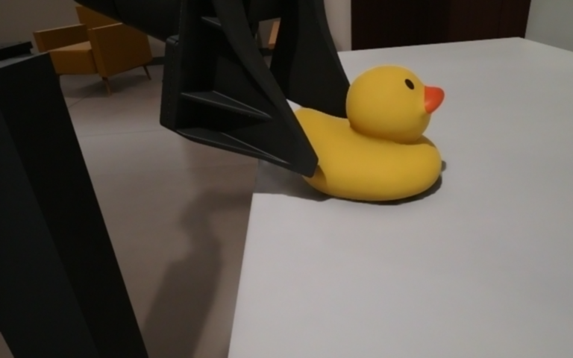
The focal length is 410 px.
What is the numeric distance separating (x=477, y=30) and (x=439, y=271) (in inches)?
77.70

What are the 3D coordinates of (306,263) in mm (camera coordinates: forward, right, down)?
(187, 9, 39)

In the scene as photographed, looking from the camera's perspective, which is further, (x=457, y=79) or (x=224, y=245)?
(x=224, y=245)

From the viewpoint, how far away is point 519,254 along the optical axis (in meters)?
0.18

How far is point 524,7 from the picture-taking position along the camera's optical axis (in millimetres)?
1457

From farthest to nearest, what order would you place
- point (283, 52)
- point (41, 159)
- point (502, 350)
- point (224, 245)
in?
point (224, 245), point (41, 159), point (283, 52), point (502, 350)

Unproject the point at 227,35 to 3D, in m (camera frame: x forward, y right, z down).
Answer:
(0.187, -0.027, -0.066)

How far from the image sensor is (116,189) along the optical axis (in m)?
2.02

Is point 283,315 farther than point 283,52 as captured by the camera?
No

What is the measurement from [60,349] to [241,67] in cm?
66.1

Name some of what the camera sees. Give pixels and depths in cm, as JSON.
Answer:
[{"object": "yellow duck toy", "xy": [381, 129], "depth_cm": 21.5}]

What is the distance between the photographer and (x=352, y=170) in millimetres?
220

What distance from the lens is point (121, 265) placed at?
4.795 ft

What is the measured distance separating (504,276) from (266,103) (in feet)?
0.44

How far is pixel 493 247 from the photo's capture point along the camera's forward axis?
187 mm

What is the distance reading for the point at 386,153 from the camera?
221 millimetres

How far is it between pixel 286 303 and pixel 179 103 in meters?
0.12

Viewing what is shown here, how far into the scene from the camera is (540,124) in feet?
1.03
